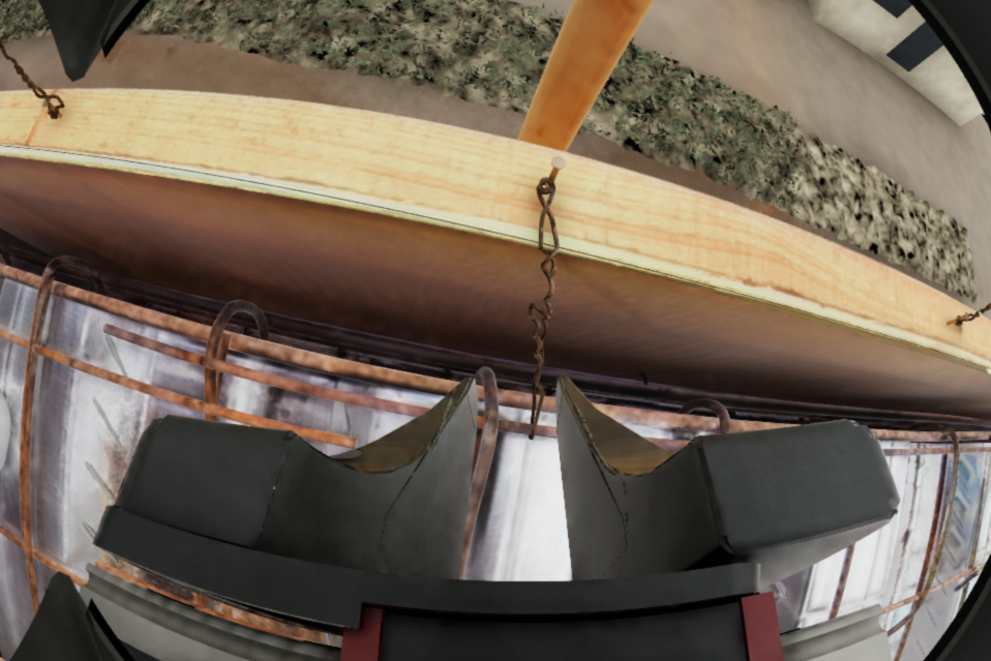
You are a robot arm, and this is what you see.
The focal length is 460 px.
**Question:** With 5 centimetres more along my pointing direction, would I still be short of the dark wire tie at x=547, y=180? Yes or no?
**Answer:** Yes.

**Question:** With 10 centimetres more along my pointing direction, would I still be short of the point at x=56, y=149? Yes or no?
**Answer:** No.

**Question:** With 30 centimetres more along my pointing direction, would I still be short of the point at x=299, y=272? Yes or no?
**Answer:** No.

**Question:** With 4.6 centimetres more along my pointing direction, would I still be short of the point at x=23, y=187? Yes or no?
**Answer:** Yes.

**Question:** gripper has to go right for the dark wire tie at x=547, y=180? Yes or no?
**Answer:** Yes.

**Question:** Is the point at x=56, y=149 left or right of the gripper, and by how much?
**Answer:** Left: 24.0 centimetres.

